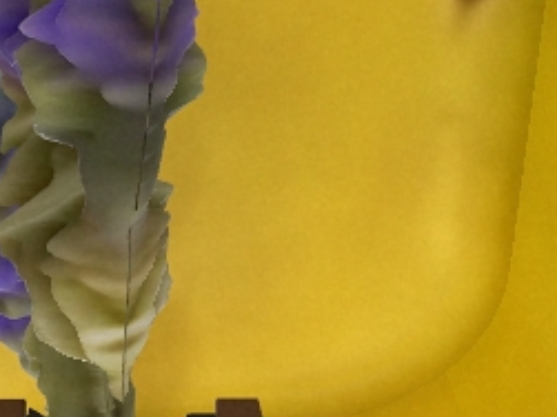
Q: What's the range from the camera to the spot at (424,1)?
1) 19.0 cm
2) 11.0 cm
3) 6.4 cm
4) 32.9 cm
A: 1
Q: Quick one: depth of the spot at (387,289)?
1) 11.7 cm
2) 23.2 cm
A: 2
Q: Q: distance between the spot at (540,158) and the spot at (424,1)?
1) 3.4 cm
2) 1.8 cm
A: 1
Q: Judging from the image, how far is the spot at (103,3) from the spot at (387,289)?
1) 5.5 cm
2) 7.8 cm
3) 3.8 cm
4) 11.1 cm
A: 4
